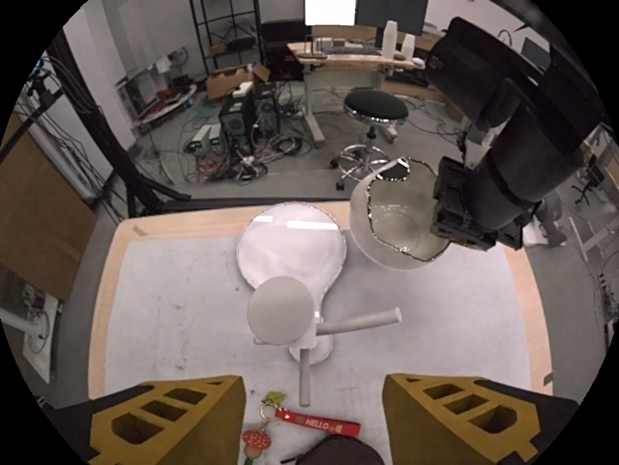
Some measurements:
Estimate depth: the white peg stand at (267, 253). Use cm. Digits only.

33.3

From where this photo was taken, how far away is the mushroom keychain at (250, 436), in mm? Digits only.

183

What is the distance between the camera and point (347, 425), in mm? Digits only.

200

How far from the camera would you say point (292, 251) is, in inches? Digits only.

13.1

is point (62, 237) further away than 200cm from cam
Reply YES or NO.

NO.

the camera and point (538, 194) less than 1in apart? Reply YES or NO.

NO.

